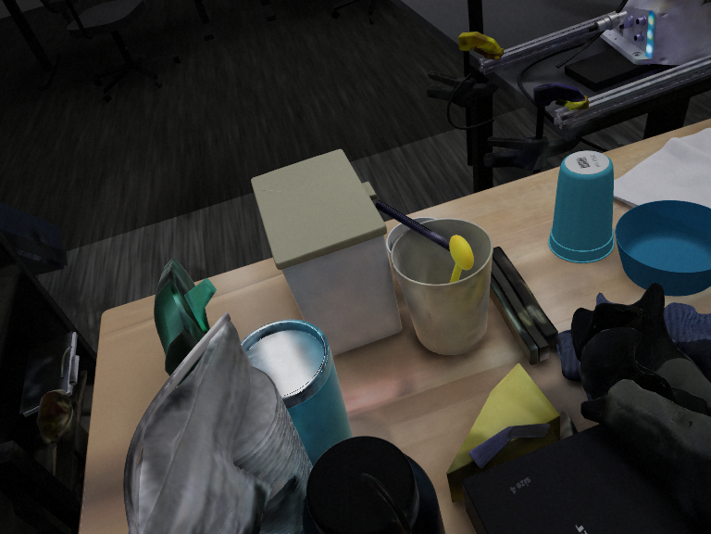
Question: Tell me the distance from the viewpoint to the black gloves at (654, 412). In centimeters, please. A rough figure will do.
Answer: 44

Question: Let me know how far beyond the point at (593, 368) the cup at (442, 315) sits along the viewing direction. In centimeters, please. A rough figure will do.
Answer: 10

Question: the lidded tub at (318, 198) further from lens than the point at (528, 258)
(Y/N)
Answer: N

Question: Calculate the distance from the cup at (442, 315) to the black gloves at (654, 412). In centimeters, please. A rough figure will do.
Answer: 21

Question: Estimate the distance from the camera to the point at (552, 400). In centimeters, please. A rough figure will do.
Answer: 58

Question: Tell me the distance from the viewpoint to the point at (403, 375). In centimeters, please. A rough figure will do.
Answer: 64

